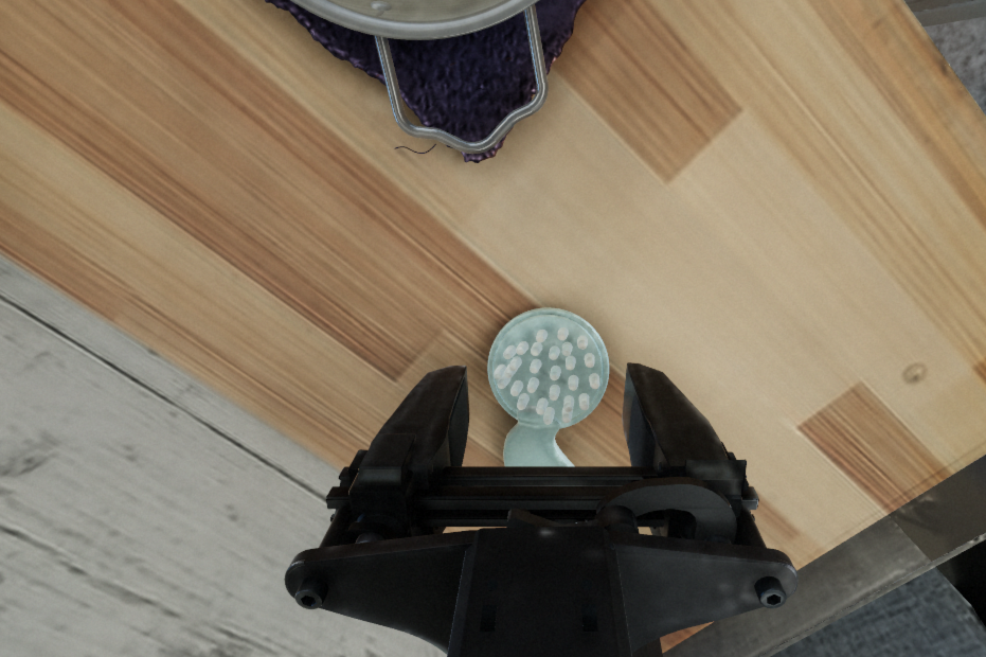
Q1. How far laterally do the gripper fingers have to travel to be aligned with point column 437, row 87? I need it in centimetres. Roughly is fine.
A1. left by 3

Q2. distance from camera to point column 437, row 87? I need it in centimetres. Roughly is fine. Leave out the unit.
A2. 13

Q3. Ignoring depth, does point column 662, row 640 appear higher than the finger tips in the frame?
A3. no

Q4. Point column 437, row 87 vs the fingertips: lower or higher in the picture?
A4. higher

